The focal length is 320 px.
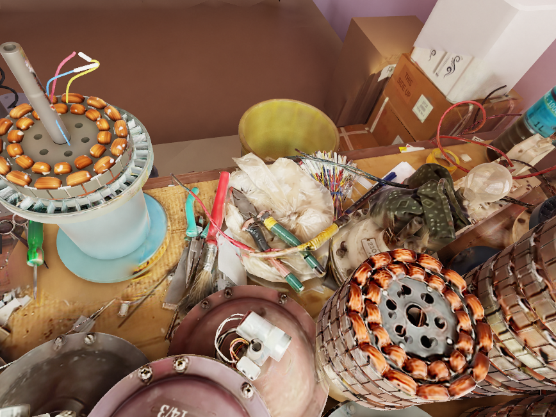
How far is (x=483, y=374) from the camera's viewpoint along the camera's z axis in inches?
9.65

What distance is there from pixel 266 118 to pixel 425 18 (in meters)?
1.22

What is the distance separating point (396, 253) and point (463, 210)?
22.9cm

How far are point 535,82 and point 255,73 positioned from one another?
4.444ft

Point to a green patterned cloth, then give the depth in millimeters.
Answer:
(435, 186), 400 millimeters

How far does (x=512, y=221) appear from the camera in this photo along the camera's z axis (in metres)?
0.58

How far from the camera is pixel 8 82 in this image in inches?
64.27

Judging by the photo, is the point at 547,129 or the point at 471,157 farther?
the point at 471,157

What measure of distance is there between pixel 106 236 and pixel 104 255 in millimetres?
56

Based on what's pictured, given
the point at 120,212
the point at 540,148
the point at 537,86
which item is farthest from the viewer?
the point at 537,86

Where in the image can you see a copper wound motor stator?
[49, 156]

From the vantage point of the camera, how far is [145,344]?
1.244ft

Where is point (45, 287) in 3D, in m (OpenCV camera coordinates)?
(-0.301, 0.103, 0.398)

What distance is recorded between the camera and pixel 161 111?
5.495ft

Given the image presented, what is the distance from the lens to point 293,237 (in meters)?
0.45

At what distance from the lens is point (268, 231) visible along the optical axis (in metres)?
0.47

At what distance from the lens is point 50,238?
0.44 meters

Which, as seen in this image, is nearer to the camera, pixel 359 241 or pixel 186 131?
pixel 359 241

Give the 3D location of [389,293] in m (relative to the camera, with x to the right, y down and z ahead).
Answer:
(0.094, 0.072, 0.274)
